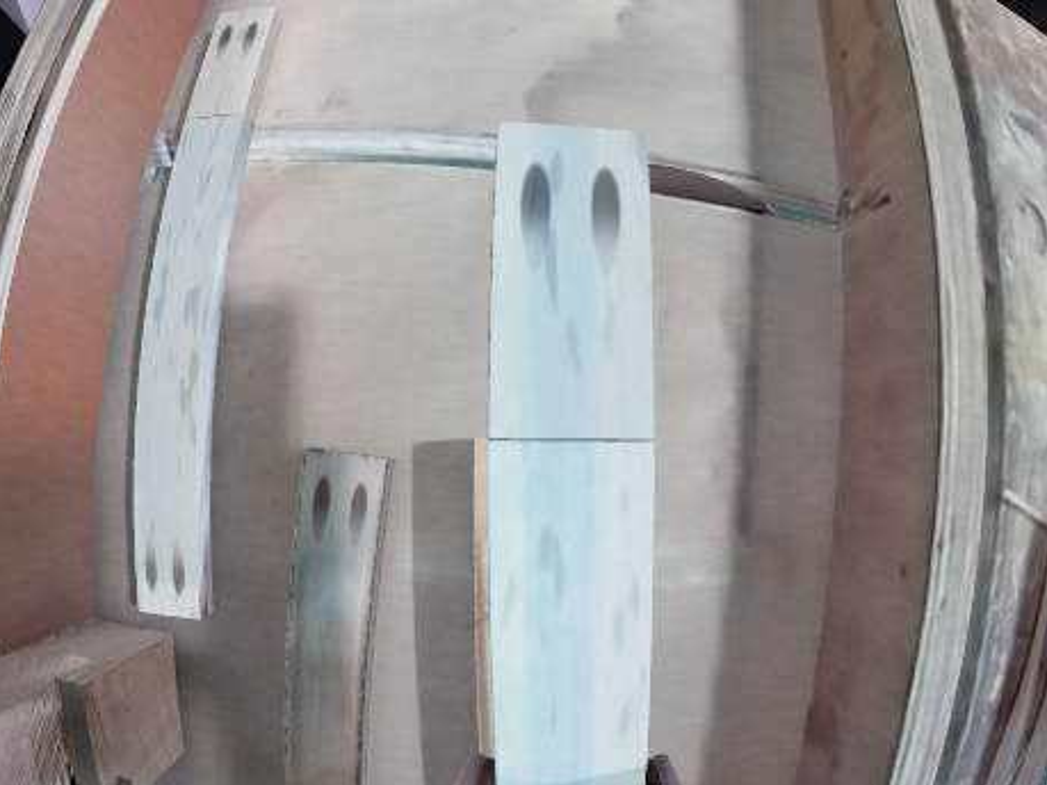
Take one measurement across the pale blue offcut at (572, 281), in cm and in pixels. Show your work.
Physical span: about 4.3 cm
Endpoints: (490, 281), (652, 281)
Span in pixels = 652 - 490 = 162 px
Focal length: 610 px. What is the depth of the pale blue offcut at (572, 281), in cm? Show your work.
Depth = focal length * physical span / span in pixels = 610 * 4.3 / 162 = 16.2 cm
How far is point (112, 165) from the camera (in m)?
0.263
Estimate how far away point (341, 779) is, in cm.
27.3
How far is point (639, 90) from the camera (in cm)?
35.3
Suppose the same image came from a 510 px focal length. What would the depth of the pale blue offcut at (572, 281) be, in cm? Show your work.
Depth = focal length * physical span / span in pixels = 510 * 4.3 / 162 = 13.5 cm
